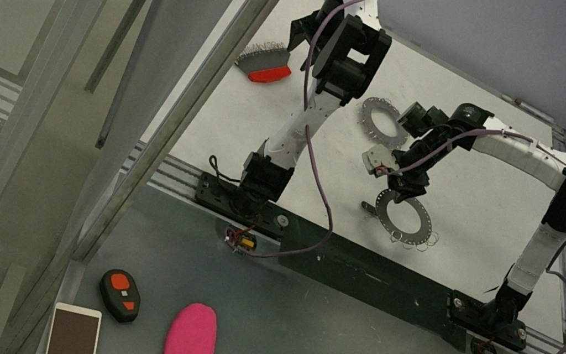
- So how far away from us is the perforated grey ring seen at (x=396, y=139) in this picture?
(a) 223 centimetres (b) 56 centimetres (c) 112 centimetres (d) 28 centimetres
- a
- Depth estimate for the metal disc seen at (x=392, y=228), please.
(a) 194 centimetres (b) 127 centimetres (c) 452 centimetres (d) 296 centimetres
- a
- How far apart are the key holder seen at (x=275, y=68) and the metal disc seen at (x=392, y=228) in real space, point to point?
(a) 23 centimetres (b) 48 centimetres
- b
- The black gadget seen at (x=118, y=300) and the key holder seen at (x=275, y=68): which one is nearer to the camera?
(a) the key holder (b) the black gadget
- b
- Can you tell how much farther the camera is from point (x=402, y=93) than from point (x=194, y=167)?
(a) 33 centimetres (b) 47 centimetres (c) 23 centimetres
- b
